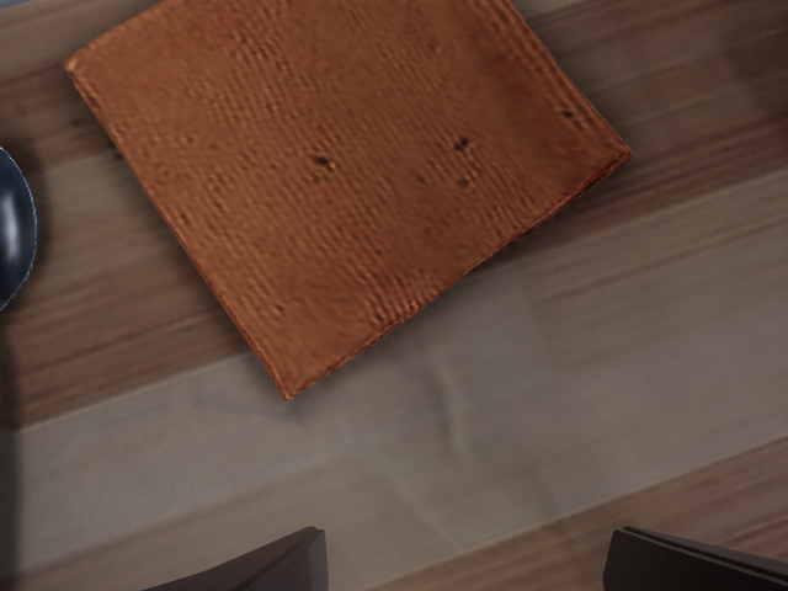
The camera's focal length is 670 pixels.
sideways alignment to the orange folded cloth near (330, 206)	25 mm left
the orange folded cloth near (330, 206) offset above or below gripper aim (wrist camera)	23 mm up
point (324, 11) offset from fingertips	27 mm left / 61 mm up / 108 mm forward
fingertip plane to the orange folded cloth near (330, 206)	78 mm
wrist-cam fingertip alignment to point (578, 168)	32 mm right / 31 mm up
point (257, 454) left or right of hand	left
